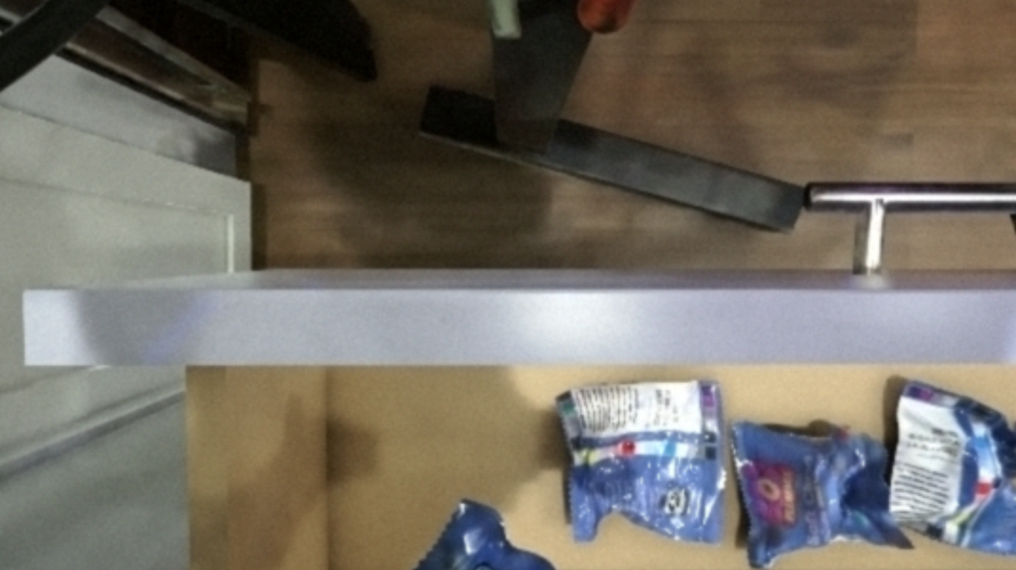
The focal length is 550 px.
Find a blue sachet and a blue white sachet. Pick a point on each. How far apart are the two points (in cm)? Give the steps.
Blue sachet: at (673, 430), depth ~ 25.1 cm
Blue white sachet: at (944, 476), depth ~ 24.5 cm
Offset across the image ~ 12.0 cm
Depth offset = 25.1 - 24.5 = 0.6 cm
Distance = sqrt(offset across the image**2 + depth offset**2) = sqrt(12.0**2 + 0.6**2) = 12.0 cm
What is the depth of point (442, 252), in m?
1.02
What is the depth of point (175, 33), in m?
0.71
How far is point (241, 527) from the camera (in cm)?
17.7
